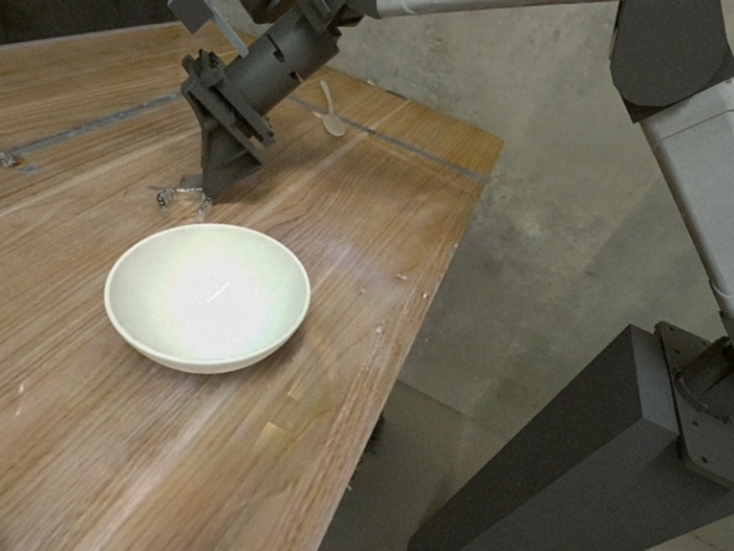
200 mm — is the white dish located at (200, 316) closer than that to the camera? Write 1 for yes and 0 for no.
0
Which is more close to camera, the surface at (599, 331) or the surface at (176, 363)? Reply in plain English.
The closer one is the surface at (176, 363).
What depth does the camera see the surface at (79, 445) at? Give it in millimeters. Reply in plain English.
The depth is 266 mm.
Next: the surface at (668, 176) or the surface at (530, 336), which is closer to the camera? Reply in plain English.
The surface at (668, 176) is nearer the lens.
